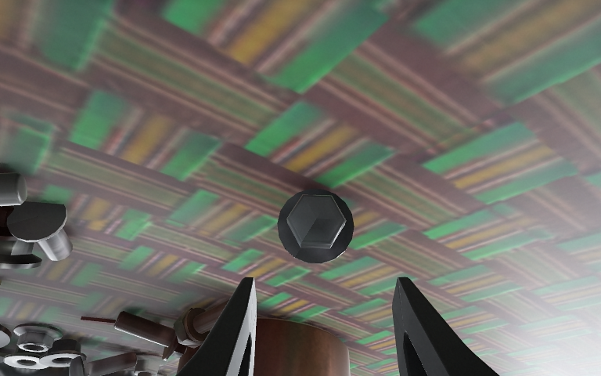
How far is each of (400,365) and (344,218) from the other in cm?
4.5

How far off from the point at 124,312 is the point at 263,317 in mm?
78

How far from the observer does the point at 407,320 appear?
114mm

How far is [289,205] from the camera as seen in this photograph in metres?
0.142

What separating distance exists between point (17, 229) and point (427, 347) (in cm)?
14.0

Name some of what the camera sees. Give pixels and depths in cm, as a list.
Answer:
- grey bolt (40, 223): 15.4 cm
- dark grey metal hardware (311, 229): 13.2 cm
- loose nut (70, 351): 27.1 cm

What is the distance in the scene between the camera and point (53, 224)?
0.154m

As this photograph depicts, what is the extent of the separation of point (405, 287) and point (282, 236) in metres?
0.042

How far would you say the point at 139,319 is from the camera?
247 mm

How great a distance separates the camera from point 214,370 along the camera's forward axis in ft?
0.284

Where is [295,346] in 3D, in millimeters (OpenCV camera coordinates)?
(-3, 89, 244)

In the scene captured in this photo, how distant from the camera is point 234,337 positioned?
97 mm

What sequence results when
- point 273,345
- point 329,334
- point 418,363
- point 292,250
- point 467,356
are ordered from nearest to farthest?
point 467,356 < point 418,363 < point 292,250 < point 273,345 < point 329,334

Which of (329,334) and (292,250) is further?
(329,334)

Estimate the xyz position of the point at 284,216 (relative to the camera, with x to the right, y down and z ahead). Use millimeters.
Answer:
(-5, 9, 141)

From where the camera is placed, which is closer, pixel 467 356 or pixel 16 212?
pixel 467 356

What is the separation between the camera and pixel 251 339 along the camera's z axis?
0.390 feet

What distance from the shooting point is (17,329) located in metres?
0.260
